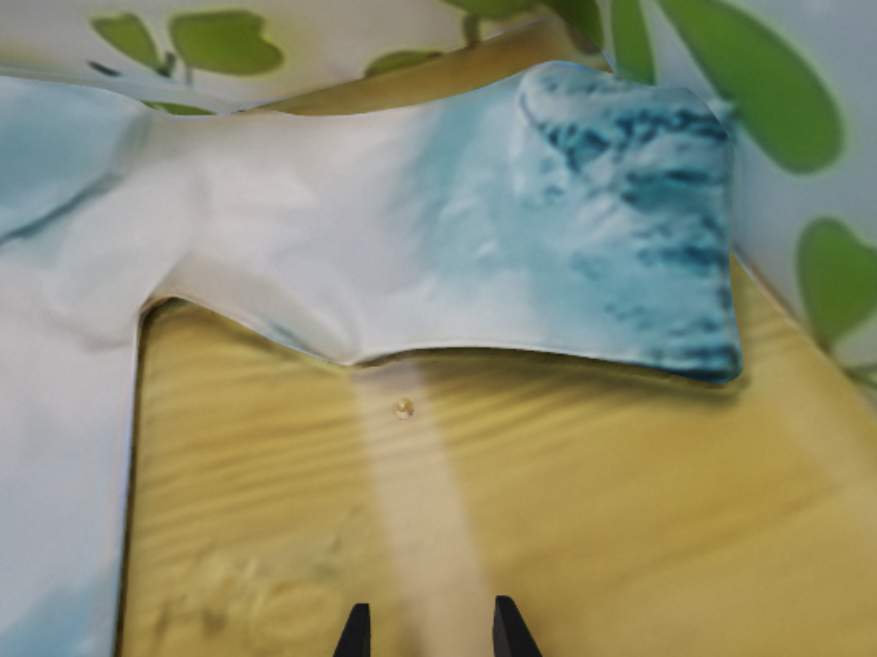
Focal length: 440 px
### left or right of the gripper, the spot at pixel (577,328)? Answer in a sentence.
The side of the gripper that the spot at pixel (577,328) is on is the right.

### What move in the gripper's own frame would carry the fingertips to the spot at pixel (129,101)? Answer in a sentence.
The gripper-frame move from the fingertips to the spot at pixel (129,101) is 14.6 cm to the left, 10.8 cm up and 16.9 cm forward.

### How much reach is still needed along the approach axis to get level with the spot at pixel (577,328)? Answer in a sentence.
The approach-axis offset between the TCP and the spot at pixel (577,328) is 8.5 cm.

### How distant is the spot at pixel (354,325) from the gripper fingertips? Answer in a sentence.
The separation between the fingertips and the spot at pixel (354,325) measures 10.5 cm.

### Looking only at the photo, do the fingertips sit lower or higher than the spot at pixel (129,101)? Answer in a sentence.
The fingertips are lower in the photo.

